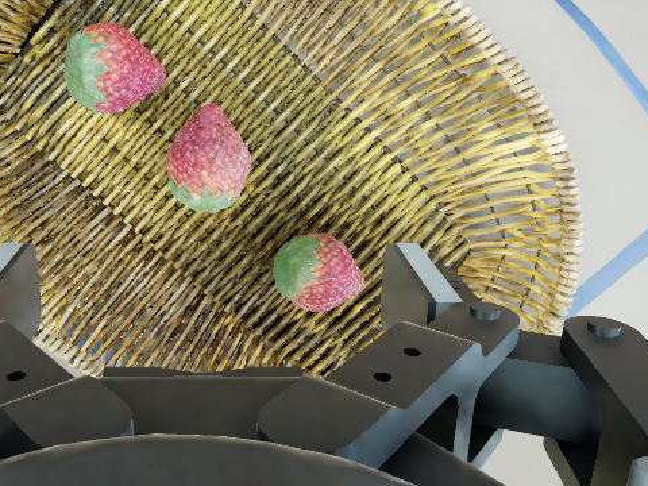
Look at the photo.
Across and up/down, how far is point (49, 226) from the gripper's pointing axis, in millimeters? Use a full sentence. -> To center point (49, 226) on the tool axis, the gripper moves 69 millimeters left and 24 millimeters down.
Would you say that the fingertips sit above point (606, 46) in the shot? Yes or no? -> No.
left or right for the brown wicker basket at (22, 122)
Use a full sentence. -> Compared with the jaws, the brown wicker basket at (22, 122) is off to the left.
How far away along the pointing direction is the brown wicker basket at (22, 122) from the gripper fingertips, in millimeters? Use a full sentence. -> Along where the gripper points, the separation between its tips and the brown wicker basket at (22, 122) is 116 millimeters.
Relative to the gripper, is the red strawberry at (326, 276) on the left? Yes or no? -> no
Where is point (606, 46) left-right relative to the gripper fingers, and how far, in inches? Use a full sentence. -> The TCP must translate sideways to align with point (606, 46), by 6.0 inches right.
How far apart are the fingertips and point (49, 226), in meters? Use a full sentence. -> From the fingertips, the distance to point (49, 226) comes to 0.133 meters.
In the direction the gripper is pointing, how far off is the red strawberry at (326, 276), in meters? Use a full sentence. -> The approach depth from the fingertips to the red strawberry at (326, 276) is about 0.088 meters.
